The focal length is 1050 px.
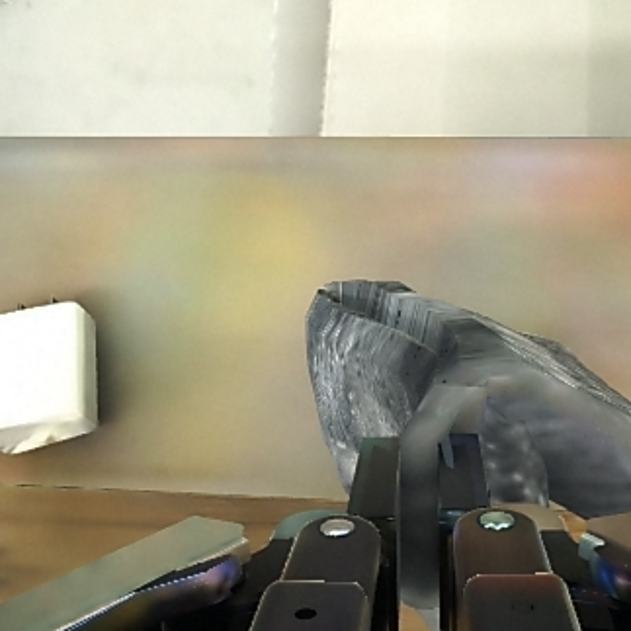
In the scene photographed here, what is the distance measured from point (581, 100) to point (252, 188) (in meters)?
0.924

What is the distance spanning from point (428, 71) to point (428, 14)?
79 millimetres

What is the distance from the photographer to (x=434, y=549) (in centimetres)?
17.9

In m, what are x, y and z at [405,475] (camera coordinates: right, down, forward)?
(0.015, 0.027, 0.179)

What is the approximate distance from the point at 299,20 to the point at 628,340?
42.04 inches

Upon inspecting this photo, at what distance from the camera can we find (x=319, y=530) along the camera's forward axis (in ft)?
0.483

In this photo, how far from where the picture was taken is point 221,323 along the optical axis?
0.428m

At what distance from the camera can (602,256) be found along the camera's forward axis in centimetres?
39.7

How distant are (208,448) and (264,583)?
277 mm

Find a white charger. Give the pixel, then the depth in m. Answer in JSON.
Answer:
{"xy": [55, 381], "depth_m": 0.405}

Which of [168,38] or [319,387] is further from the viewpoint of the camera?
[168,38]

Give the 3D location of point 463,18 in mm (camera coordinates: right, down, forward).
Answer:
(190, -382, 1318)

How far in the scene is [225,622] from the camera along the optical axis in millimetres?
141

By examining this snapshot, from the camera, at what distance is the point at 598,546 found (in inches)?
5.44

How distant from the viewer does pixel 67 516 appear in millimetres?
564

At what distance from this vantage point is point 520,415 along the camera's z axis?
194 millimetres
